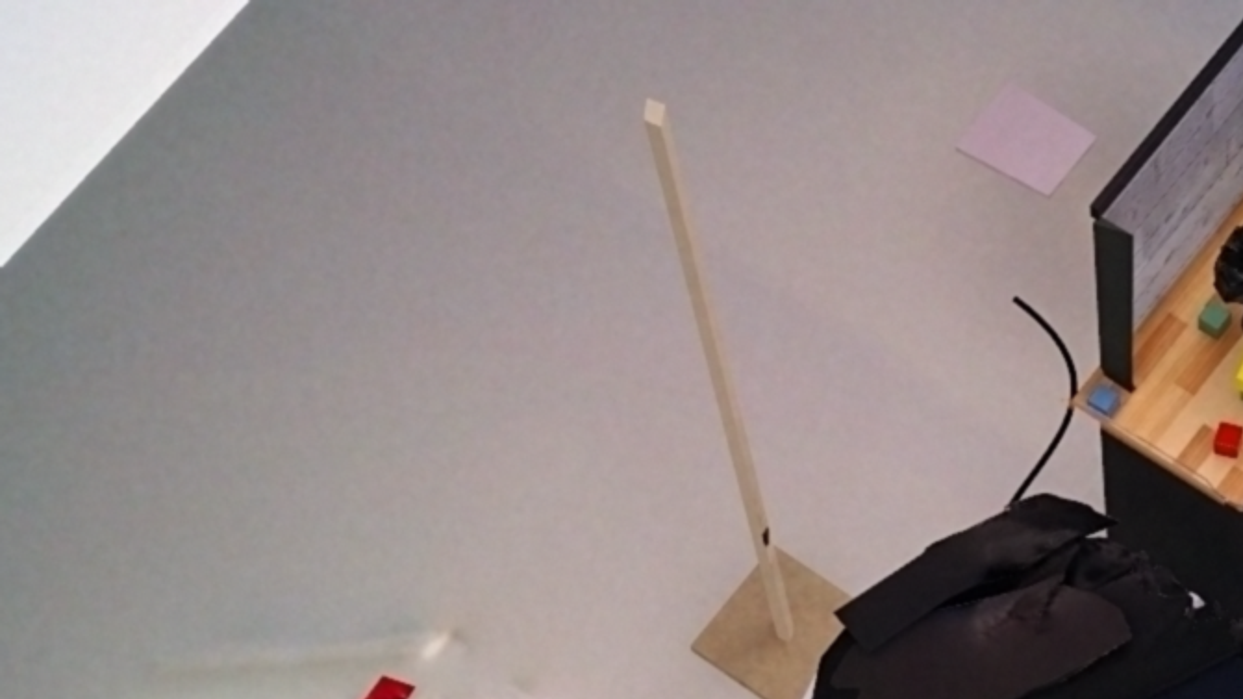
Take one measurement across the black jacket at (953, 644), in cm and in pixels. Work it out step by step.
Physical size ≈ 43.3 cm
Edge pixels: (815, 686), (1174, 578)
Size in the image = sqrt((1174 - 815)^2 + (686 - 578)^2) = 375 px
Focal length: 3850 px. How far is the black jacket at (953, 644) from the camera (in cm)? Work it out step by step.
Distance from the camera = focal length * physical size / size in the image = 3850 * 43.3 / 375 = 444.5 cm
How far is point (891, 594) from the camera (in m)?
4.481
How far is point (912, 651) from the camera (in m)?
4.452
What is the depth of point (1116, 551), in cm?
445.8
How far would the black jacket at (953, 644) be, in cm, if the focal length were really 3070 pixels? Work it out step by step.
Distance from the camera = focal length * physical size / size in the image = 3070 * 43.3 / 375 = 354.5 cm
